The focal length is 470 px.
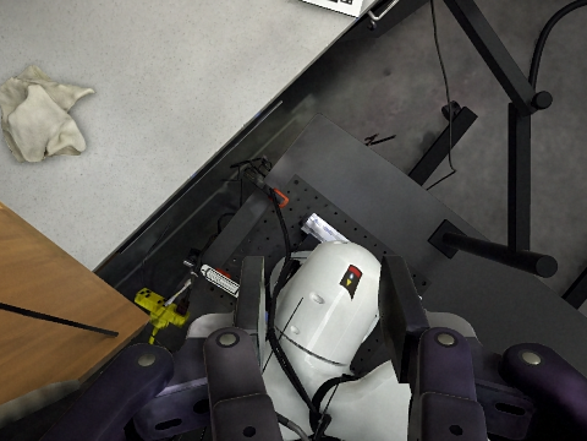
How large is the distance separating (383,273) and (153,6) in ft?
2.89

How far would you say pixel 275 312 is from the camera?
57.2 cm

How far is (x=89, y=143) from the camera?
34.89 inches

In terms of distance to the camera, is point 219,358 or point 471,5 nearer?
point 219,358

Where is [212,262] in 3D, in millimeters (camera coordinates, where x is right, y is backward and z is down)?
(-167, -957, 87)

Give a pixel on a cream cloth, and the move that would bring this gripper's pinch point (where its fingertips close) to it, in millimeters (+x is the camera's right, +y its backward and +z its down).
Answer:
(36, 108), offset (-478, -684, -224)

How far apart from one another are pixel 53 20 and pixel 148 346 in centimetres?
95.9

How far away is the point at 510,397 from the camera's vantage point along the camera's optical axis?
0.359 ft

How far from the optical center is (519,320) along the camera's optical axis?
3.150 feet

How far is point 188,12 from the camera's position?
873mm

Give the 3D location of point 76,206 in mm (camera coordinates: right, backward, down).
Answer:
(-416, -892, -27)

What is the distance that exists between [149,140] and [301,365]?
555 mm

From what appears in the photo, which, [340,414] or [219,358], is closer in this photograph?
[219,358]

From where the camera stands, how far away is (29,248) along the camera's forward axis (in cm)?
35.8

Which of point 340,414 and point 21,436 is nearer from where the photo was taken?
point 21,436

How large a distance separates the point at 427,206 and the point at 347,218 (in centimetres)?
16.4

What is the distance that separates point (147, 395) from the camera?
102mm

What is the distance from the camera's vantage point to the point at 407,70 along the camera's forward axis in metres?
1.73
